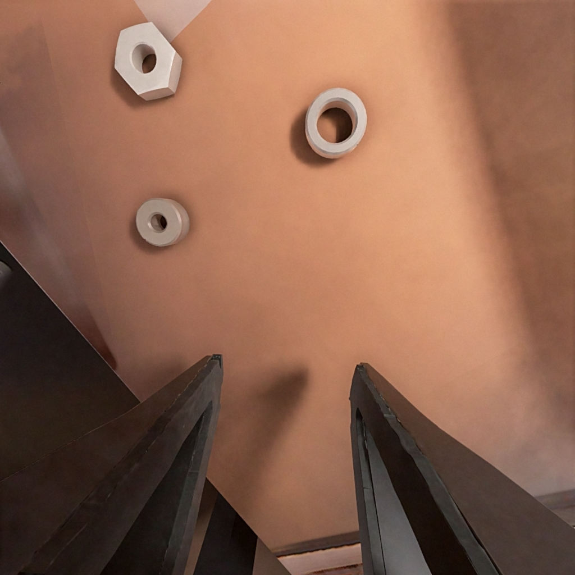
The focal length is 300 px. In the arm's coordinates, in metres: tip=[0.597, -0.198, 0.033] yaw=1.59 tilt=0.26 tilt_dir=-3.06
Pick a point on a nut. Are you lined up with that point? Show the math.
Nut: pixel (130, 40)
Where the gripper would land: (290, 340)
Offset right in the image ≈ -0.055 m
Offset up in the image ≈ 0.102 m
Image right, in the arm's axes = (cos(yaw), sin(yaw)) = (cos(1.59), sin(1.59)) = (-0.019, 1.000)
Image up, in the arm's axes = (-sin(yaw), cos(yaw)) = (-1.000, -0.019)
Move = offset right * image right + offset up * image up = -0.055 * (-0.019, 1.000) + 0.102 * (-1.000, -0.019) = (-0.101, -0.057) m
New position = tip + move = (0.597, -0.198) + (-0.101, -0.057) = (0.496, -0.255) m
Distance to move = sqrt((-0.101)^2 + (-0.057)^2) = 0.116 m
Lined up (within 0.02 m)? 0.116 >= 0.02, so no
